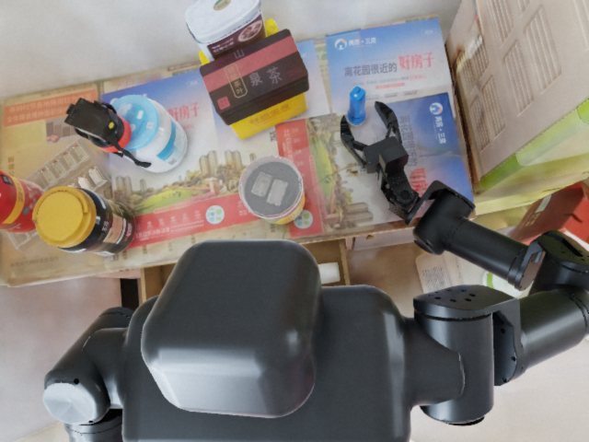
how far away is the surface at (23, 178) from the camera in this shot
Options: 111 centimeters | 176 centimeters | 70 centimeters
111 centimeters

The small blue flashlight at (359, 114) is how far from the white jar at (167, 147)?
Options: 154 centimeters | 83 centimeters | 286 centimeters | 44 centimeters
44 centimeters

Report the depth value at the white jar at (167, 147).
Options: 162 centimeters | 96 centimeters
96 centimeters

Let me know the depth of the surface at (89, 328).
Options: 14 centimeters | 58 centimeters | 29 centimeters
58 centimeters

